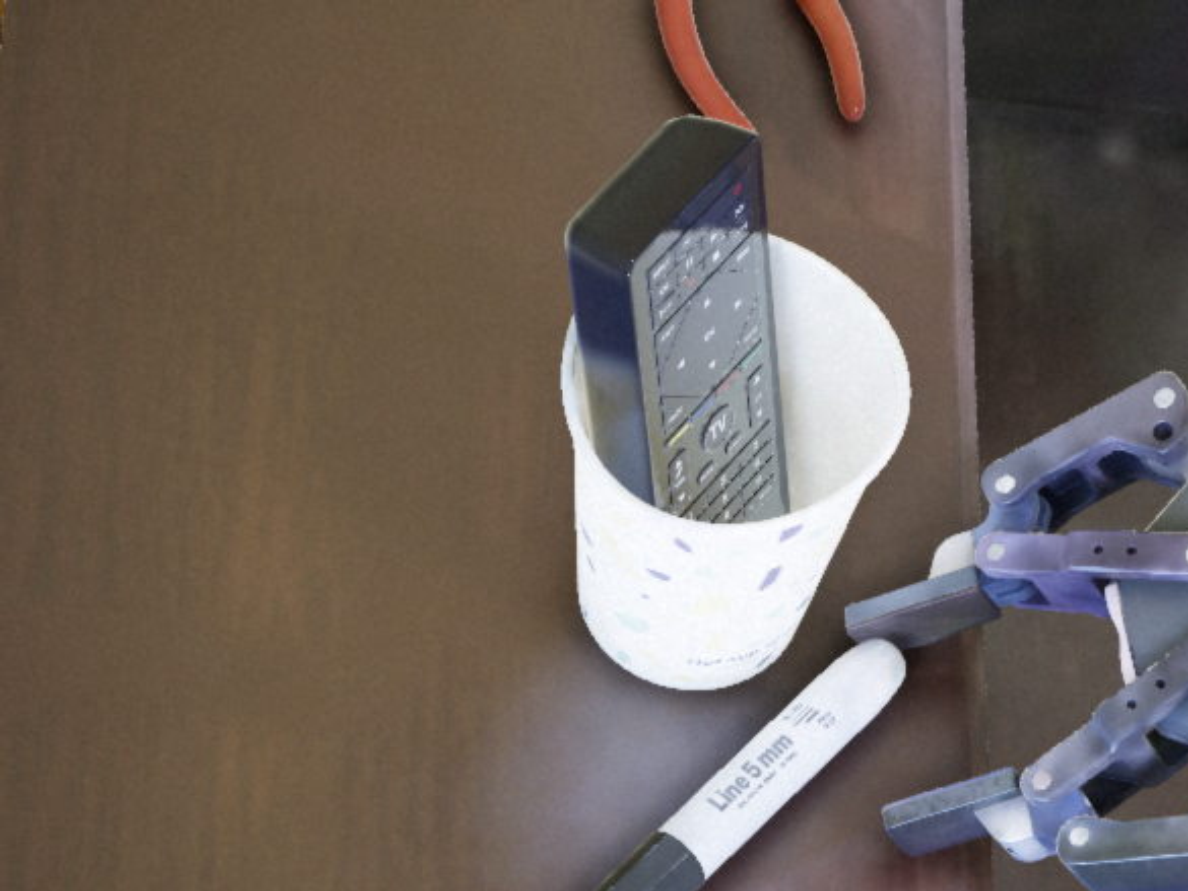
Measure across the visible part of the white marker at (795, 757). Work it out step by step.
True size ≈ 1.7 cm
Edge pixels: (765, 727), (812, 775)
Size in the image = √((812 − 765)² + (775 − 727)²) = 67 px
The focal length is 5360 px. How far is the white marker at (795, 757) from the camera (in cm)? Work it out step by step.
Depth = focal length × true size ÷ size in the image = 5360 × 1.7 ÷ 67 = 136.0 cm
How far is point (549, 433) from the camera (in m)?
1.45
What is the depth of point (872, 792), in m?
1.41
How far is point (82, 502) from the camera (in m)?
1.42
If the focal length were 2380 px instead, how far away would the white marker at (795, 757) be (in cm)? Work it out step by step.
Depth = focal length × true size ÷ size in the image = 2380 × 1.7 ÷ 67 = 60.4 cm
